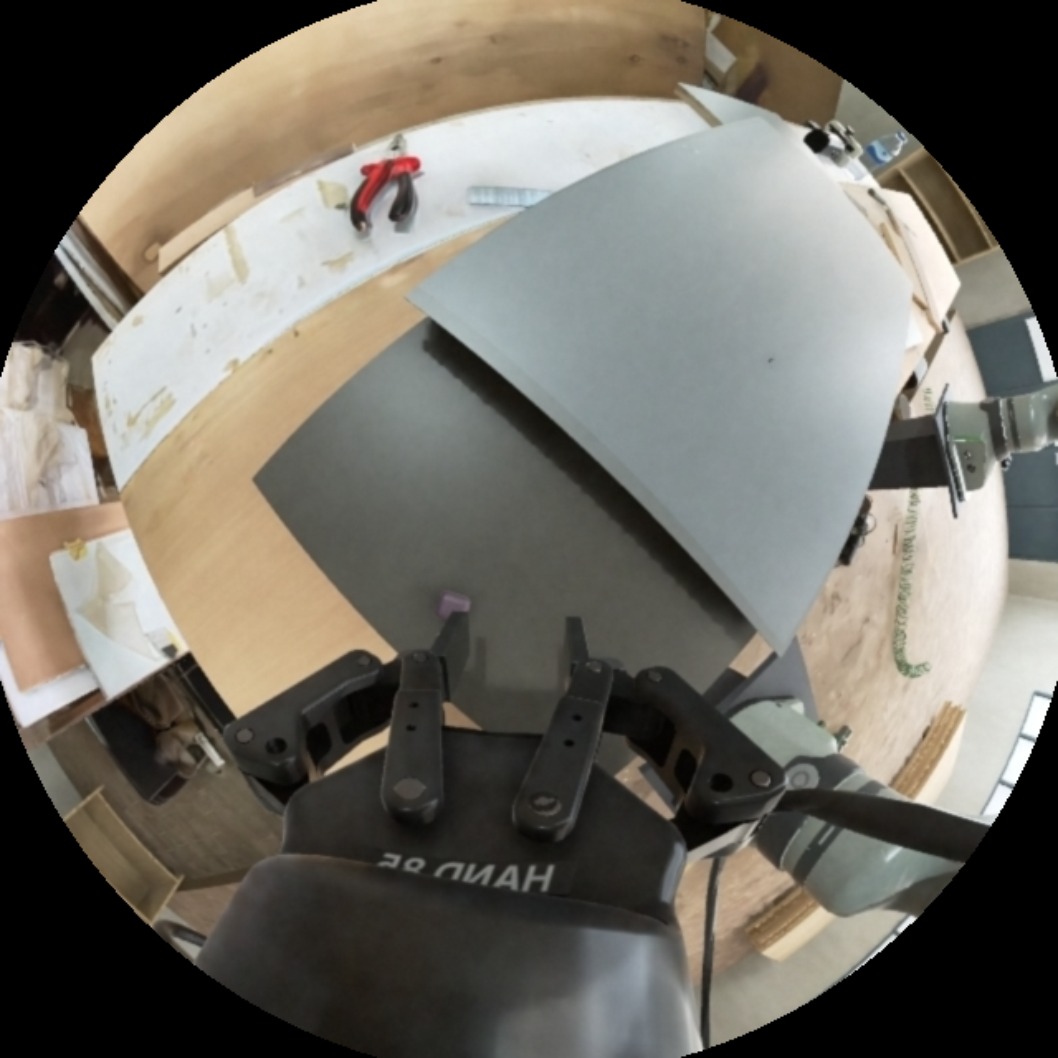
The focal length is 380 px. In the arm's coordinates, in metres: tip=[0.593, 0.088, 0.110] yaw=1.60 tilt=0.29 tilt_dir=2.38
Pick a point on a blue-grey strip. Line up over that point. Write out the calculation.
Blue-grey strip: at (528, 200)
Going straight down, the gripper lands at: (503, 602)
Error right in the picture ≈ 0.010 m
Error up in the picture ≈ 0.364 m
Picture right, in the arm's axes = (cos(yaw), sin(yaw)) = (cos(1.60), sin(1.60)) = (-0.029, 1.000)
Picture up, in the arm's axes = (-sin(yaw), cos(yaw)) = (-1.000, -0.029)
Move = error right · picture right + error up · picture up = 0.010 · (-0.029, 1.000) + 0.364 · (-1.000, -0.029) = (-0.364, -0.001) m
Goal = tip + move = (0.593, 0.088) + (-0.364, -0.001) = (0.229, 0.087) m
Distance to move = √((-0.364)² + (-0.001)²) = 0.364 m
Lined up to begin with (within 0.02 m)? 0.364 ≥ 0.02, so no
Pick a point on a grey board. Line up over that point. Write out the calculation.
Grey board: at (625, 336)
Going straight down, the gripper lands at: (503, 602)
Error right in the picture ≈ 0.060 m
Error up in the picture ≈ 0.156 m
Picture right, in the arm's axes = (cos(yaw), sin(yaw)) = (cos(1.60), sin(1.60)) = (-0.029, 1.000)
Picture up, in the arm's axes = (-sin(yaw), cos(yaw)) = (-1.000, -0.029)
Move = error right · picture right + error up · picture up = 0.060 · (-0.029, 1.000) + 0.156 · (-1.000, -0.029) = (-0.158, 0.055) m
Goal = tip + move = (0.593, 0.088) + (-0.158, 0.055) = (0.435, 0.143) m
Distance to move = √((-0.158)² + 0.055²) = 0.167 m
Lined up to begin with (within 0.02 m)? 0.167 ≥ 0.02, so no
